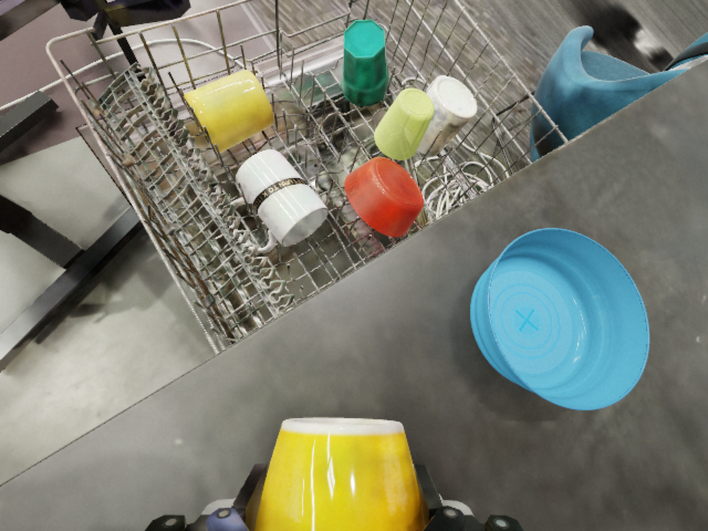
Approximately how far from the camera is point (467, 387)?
0.249m

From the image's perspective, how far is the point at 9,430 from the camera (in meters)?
0.880

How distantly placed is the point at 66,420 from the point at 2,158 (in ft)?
2.712

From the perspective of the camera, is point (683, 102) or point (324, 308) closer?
point (324, 308)

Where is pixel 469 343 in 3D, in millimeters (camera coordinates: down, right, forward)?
(59, 88, 258)

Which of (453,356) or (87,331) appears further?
(87,331)

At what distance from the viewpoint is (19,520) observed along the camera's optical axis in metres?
0.186

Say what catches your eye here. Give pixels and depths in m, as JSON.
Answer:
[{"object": "white mug", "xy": [269, 185], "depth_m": 0.456}, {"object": "light green cup", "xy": [392, 138], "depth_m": 0.524}, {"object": "dishwasher dish rack", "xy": [333, 173], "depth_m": 0.567}, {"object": "red bowl", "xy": [391, 205], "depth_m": 0.440}, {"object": "blue bowl", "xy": [565, 329], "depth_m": 0.272}, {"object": "yellow mug", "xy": [231, 106], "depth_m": 0.469}]

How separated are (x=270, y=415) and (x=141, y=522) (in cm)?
8.8

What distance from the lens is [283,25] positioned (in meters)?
1.382

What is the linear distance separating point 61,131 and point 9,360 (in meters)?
0.723

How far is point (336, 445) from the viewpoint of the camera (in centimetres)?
14.8

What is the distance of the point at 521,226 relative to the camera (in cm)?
29.5

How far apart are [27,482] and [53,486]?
1.4 cm

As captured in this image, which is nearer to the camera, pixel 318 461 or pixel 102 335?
pixel 318 461

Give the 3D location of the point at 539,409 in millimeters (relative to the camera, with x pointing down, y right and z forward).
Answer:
(108, 138, 254)

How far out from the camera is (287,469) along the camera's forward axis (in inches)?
5.93

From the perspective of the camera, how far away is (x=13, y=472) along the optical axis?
33.85 inches
